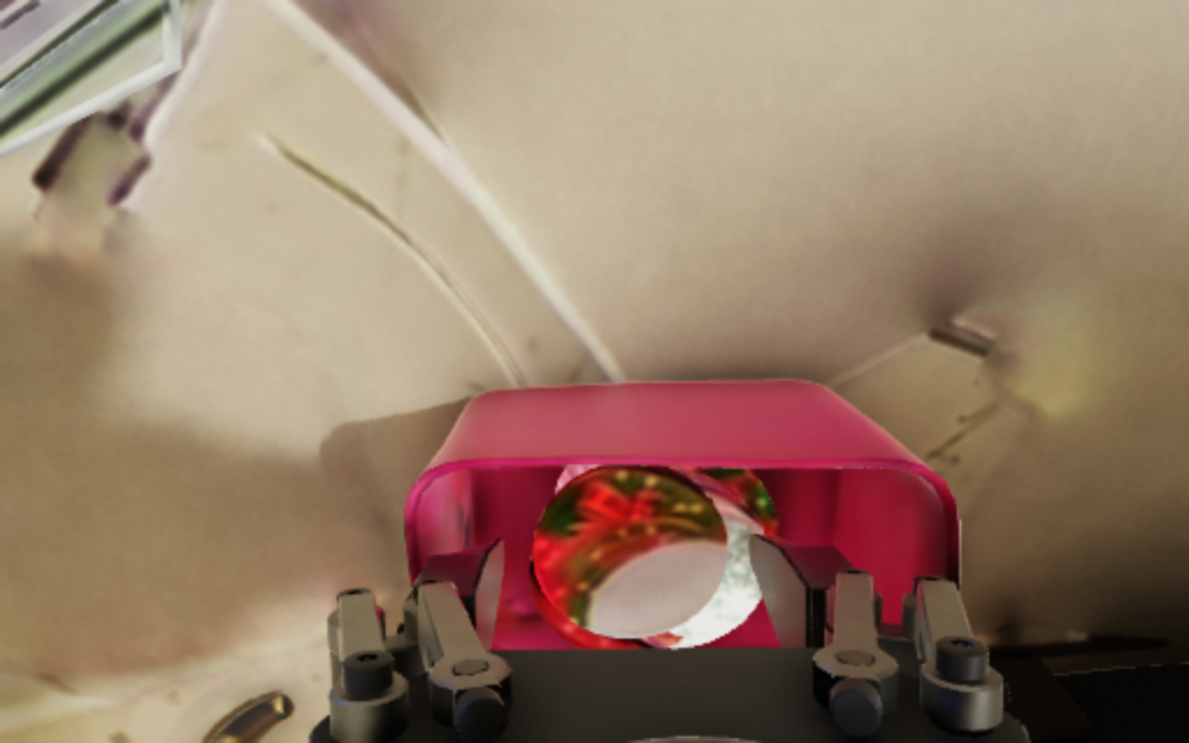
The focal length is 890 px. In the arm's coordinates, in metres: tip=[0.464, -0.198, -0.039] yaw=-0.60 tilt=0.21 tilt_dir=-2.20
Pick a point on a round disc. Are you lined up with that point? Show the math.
Round disc: at (609, 563)
Going straight down, the gripper lands at: (625, 532)
Gap right in the image ~ -0.005 m
Gap up in the image ~ -0.009 m
Image right, in the arm's axes = (cos(yaw), sin(yaw)) = (cos(-0.60), sin(-0.60)) = (0.825, -0.565)
Image up, in the arm's axes = (-sin(yaw), cos(yaw)) = (0.565, 0.825)
Move = gap right * image right + gap up * image up = -0.005 * (0.825, -0.565) + (-0.009) * (0.565, 0.825) = (-0.009, -0.005) m
New position = tip + move = (0.464, -0.198) + (-0.009, -0.005) = (0.455, -0.203) m
Distance to move = sqrt((-0.009)**2 + (-0.005)**2) = 0.010 m
Lined up (within 0.02 m)? 0.010 < 0.02, so yes
